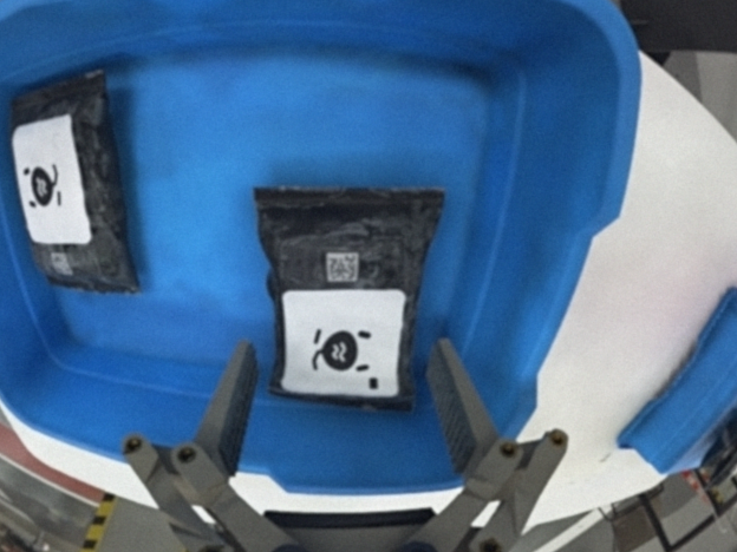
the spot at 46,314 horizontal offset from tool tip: 8 in left
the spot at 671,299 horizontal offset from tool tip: 11 in right
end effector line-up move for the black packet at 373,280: 1 in right, 1 in up
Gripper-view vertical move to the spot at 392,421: down
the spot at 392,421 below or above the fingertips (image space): below
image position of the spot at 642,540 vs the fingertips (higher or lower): lower
